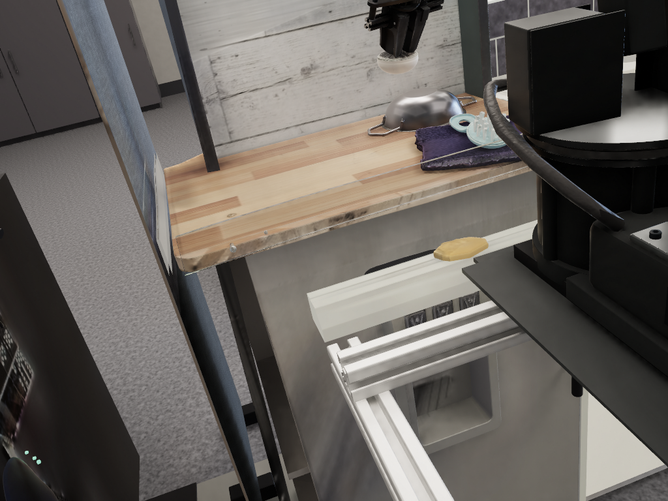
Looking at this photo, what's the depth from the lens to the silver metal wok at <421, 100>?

around 25.1 inches

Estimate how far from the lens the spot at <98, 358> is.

around 57.3 inches

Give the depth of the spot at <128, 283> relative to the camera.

around 70.6 inches

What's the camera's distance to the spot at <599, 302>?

around 10.6 inches

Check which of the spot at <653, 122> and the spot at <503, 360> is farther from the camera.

the spot at <503, 360>

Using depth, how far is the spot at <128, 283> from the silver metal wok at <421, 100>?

around 54.8 inches

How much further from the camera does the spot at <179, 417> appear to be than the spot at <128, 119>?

around 21.1 inches

